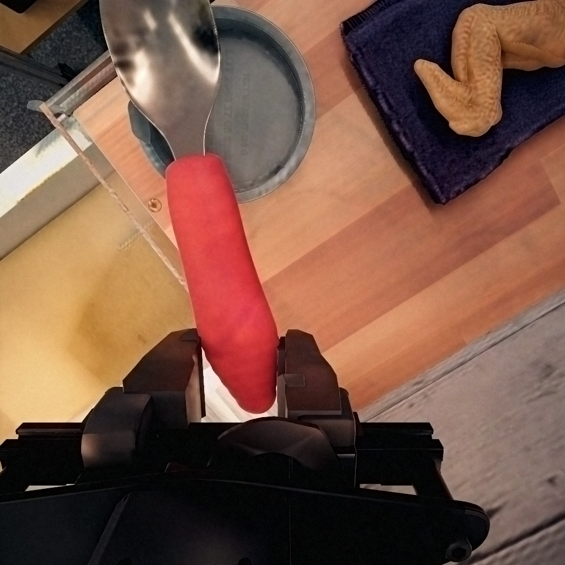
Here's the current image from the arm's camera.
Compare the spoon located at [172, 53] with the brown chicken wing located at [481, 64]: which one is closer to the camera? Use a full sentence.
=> For the spoon located at [172, 53] versus the brown chicken wing located at [481, 64], closer to the camera is the spoon.
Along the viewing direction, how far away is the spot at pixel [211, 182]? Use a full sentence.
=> From the viewpoint of this photo, the spot at pixel [211, 182] is 0.109 metres away.
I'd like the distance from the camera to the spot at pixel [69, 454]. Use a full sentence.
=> Looking through the camera, the spot at pixel [69, 454] is about 0.088 metres away.
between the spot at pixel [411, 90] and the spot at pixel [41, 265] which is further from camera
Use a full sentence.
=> Looking at the spot at pixel [411, 90] and the spot at pixel [41, 265], the one further back is the spot at pixel [41, 265].
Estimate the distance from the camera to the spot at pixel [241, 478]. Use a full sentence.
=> The range from the camera to the spot at pixel [241, 478] is 0.070 metres.
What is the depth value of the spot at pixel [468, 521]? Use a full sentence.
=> The spot at pixel [468, 521] has a depth from the camera of 0.072 metres.
